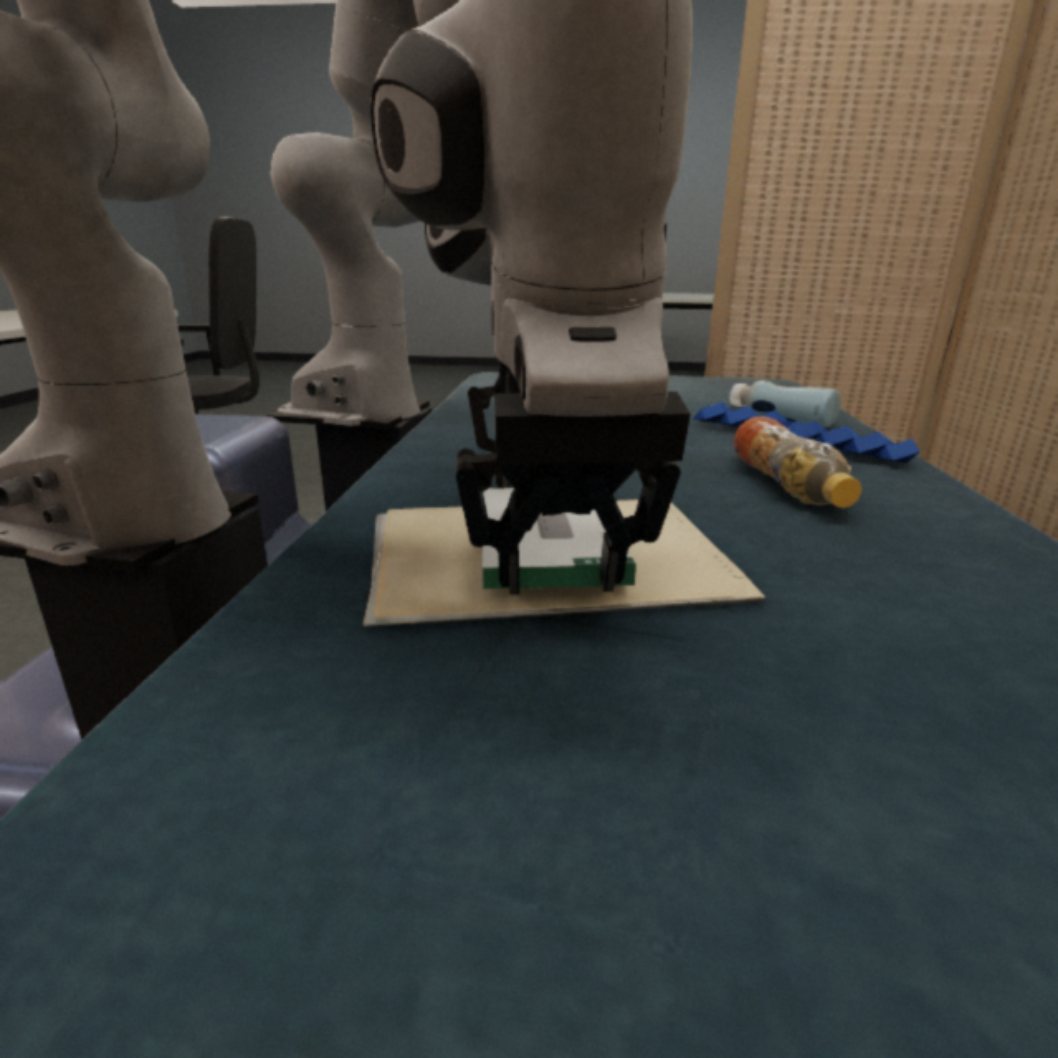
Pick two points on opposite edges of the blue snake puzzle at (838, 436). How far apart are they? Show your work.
True size: about 30.6 cm
Endpoints: (701, 408), (918, 453)
Apparent size = sqrt((918 - 701)^2 + (453 - 408)^2) = 222 px
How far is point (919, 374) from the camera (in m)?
1.440
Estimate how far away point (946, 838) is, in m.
0.292
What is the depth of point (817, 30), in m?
1.226
